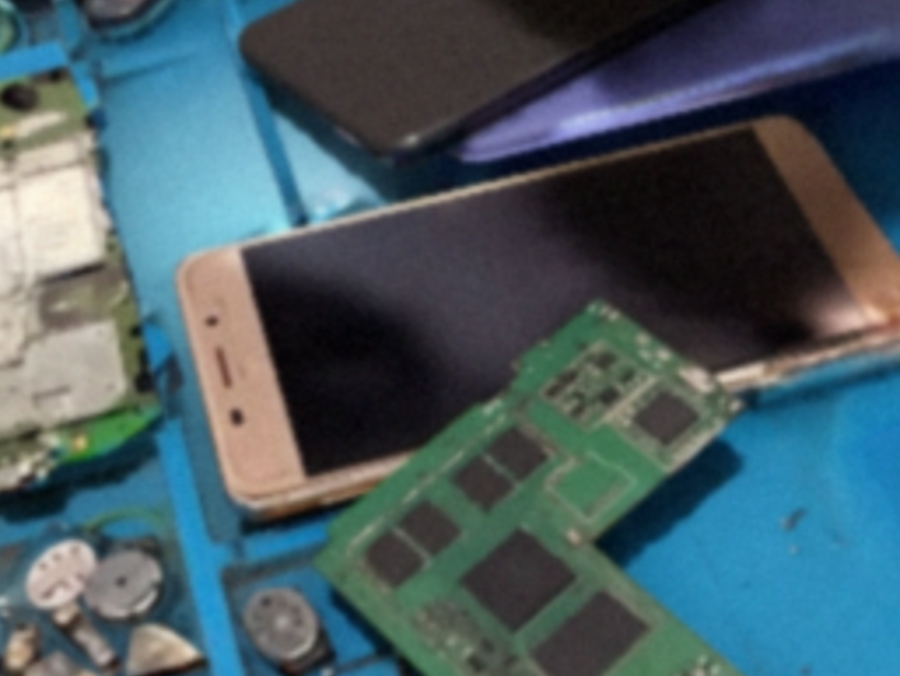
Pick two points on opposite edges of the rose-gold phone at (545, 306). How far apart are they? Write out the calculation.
Physical span ~ 15.3 cm
Opposite edges: (200, 393), (876, 224)
Span in pixels = sqrt((876 - 200)**2 + (393 - 224)**2) = 697 px
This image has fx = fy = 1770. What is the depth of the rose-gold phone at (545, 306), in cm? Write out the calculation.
Depth = focal length * physical span / span in pixels = 1770 * 15.3 / 697 = 38.9 cm
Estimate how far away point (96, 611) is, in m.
0.351
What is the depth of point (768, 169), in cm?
40.8
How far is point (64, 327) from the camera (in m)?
0.387
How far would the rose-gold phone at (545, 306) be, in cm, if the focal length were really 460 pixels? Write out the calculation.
Depth = focal length * physical span / span in pixels = 460 * 15.3 / 697 = 10.1 cm
